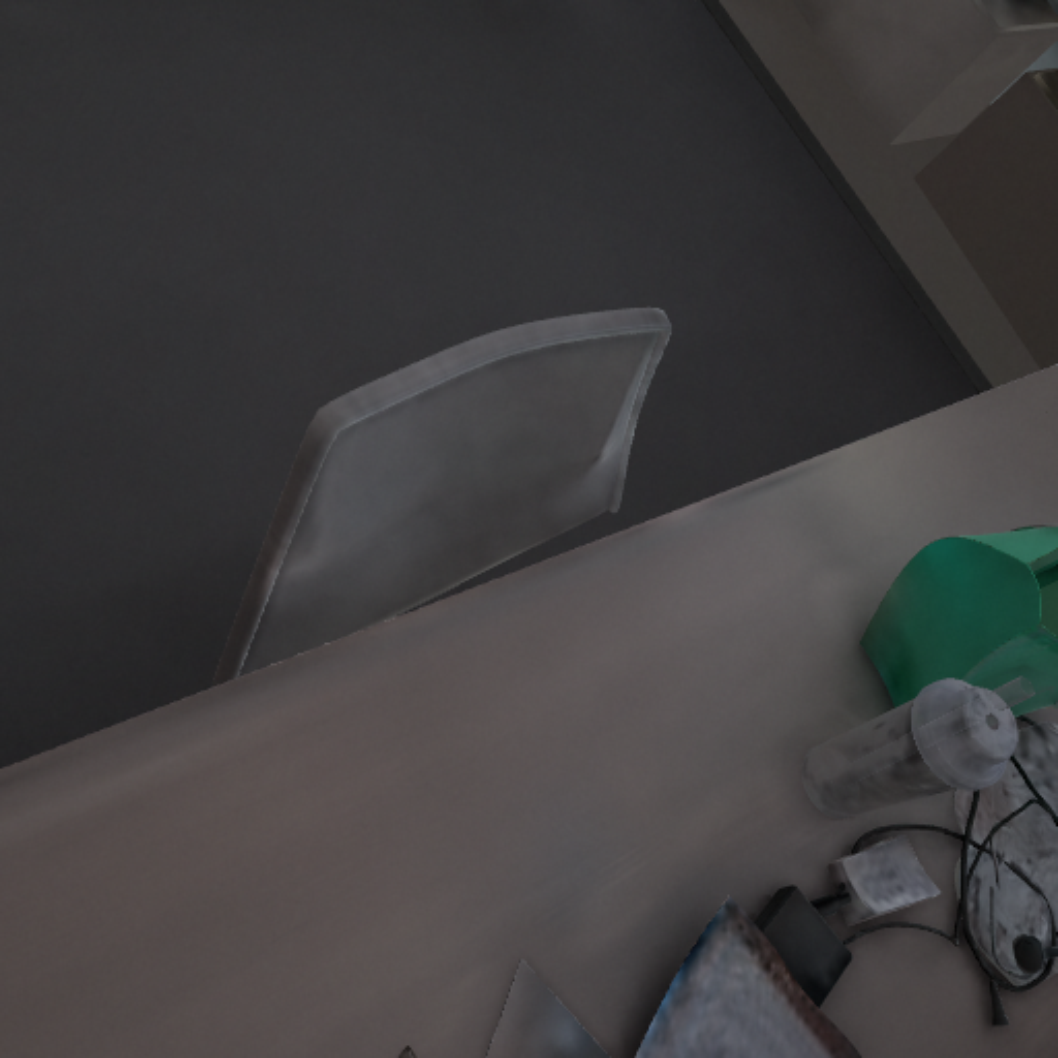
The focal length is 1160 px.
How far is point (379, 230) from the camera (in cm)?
216.3
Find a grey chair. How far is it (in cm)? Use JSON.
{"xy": [536, 412], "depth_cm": 107.4}
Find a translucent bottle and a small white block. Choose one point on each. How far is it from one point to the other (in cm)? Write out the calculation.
Translucent bottle: pixel (904, 755), depth ≈ 98.9 cm
Small white block: pixel (893, 873), depth ≈ 108.6 cm
Difference across the image ≈ 13.1 cm
Depth difference = 108.6 − 98.9 = 9.7 cm
Total distance = √(difference across the image² + depth difference²) = √(13.1² + 9.7²) = 16.3 cm
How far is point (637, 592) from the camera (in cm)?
111.7
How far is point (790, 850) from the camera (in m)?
1.070
